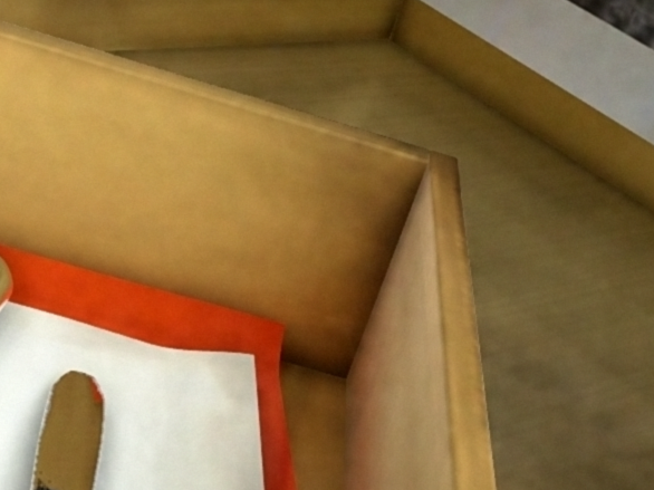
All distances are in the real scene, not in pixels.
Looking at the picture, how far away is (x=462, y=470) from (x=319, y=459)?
0.095m

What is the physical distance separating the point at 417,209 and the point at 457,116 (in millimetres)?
219

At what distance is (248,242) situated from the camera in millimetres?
338

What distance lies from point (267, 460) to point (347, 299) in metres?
0.046

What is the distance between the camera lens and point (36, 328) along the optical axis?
325 millimetres

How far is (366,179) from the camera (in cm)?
33.1

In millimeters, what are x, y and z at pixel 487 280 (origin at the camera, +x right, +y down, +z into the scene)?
(43, 10, 436)

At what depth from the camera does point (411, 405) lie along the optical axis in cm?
27.3

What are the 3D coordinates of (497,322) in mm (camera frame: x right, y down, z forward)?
(44, 20, 416)

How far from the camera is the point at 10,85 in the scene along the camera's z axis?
0.324 meters

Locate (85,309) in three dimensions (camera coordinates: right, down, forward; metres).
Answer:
(-0.051, 0.014, 0.339)

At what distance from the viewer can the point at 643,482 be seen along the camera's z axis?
368mm

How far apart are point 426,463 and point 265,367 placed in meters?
0.099

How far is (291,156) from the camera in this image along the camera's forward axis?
1.081ft

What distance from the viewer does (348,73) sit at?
54.4cm

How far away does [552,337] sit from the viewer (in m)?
0.418
